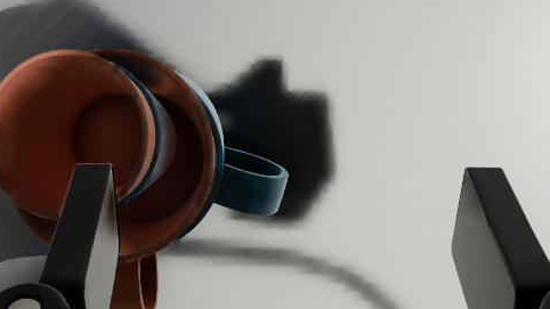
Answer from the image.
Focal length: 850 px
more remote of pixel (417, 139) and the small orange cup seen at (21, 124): pixel (417, 139)
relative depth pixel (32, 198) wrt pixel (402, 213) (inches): -3.3
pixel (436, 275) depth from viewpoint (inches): 11.5
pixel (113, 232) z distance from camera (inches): 6.4
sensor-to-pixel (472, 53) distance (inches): 10.9
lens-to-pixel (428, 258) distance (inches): 11.5
